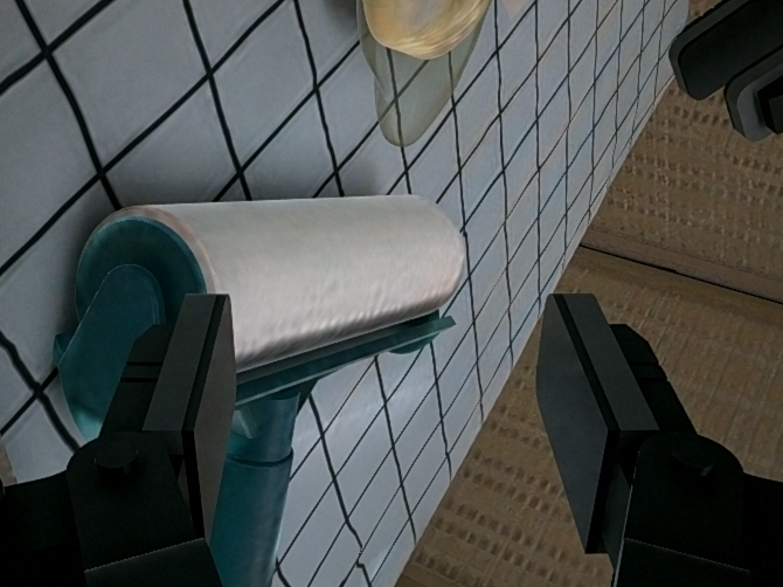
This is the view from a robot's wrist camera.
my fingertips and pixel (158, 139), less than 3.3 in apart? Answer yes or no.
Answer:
no
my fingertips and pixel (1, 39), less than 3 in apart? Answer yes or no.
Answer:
no
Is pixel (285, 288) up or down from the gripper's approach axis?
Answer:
down
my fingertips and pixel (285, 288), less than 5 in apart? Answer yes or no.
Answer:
yes
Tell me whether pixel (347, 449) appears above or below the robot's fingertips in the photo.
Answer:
below
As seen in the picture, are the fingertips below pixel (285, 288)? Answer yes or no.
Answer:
yes
